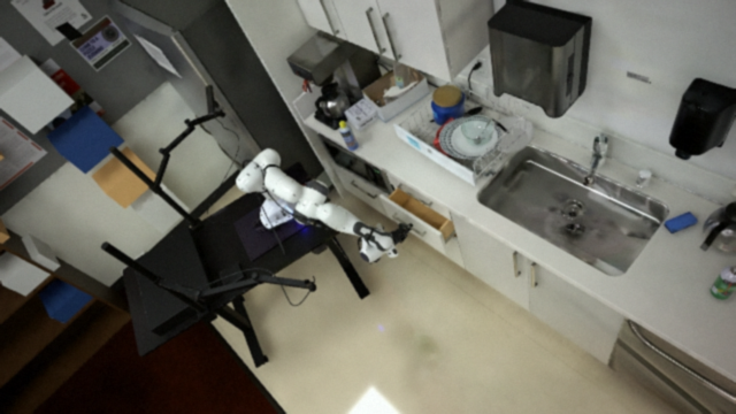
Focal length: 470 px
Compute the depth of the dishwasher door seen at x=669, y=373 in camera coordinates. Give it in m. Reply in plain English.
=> Around 1.94 metres.
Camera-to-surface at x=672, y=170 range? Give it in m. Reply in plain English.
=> Estimated at 1.97 metres.
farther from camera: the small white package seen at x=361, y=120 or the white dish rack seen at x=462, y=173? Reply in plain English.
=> The small white package is the more distant one.
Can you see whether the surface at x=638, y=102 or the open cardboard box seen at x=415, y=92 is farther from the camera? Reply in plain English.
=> The open cardboard box seen at x=415, y=92.
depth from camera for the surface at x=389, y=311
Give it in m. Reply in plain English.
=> Estimated at 3.01 metres.
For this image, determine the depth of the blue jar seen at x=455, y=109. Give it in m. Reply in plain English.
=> Looks like 2.47 metres.
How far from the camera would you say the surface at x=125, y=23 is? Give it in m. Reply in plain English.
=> Close to 2.65 metres.
